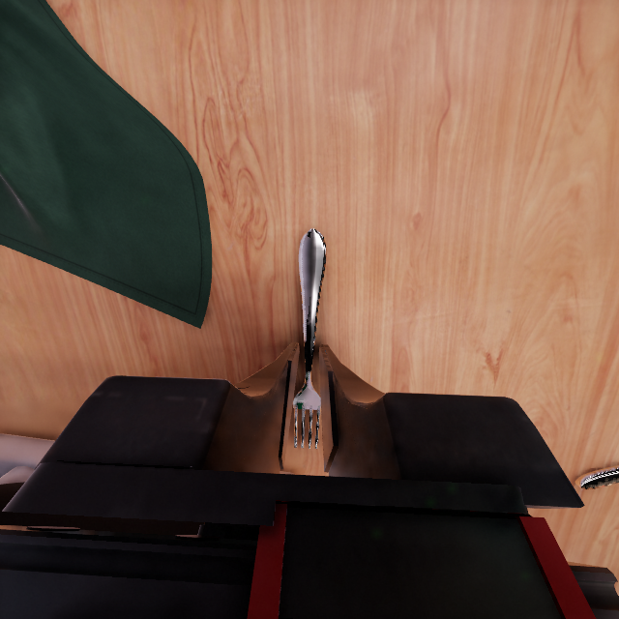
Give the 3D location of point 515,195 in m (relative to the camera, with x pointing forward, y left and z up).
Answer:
(0.128, -0.121, 0.067)

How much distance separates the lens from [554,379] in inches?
6.06

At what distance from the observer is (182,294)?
0.143 meters

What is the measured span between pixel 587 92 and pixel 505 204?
0.064 meters

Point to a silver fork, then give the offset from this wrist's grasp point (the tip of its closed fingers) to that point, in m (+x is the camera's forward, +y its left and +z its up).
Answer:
[316,242], offset (-0.010, -0.004, 0.061)

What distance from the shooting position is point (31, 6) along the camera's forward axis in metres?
0.109

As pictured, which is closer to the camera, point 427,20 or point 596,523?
point 427,20

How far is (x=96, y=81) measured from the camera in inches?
4.64

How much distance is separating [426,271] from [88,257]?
0.214m

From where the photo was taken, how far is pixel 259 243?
136mm

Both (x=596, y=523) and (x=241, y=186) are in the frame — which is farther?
(x=596, y=523)

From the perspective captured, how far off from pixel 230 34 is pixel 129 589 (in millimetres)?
196

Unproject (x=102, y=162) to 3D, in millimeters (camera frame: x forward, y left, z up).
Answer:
(126, 120, 85)

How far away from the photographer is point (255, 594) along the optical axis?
0.020m

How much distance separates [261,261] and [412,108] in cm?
11.9

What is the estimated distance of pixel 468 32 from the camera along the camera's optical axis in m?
0.112

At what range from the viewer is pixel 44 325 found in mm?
151

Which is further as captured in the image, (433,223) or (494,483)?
(433,223)
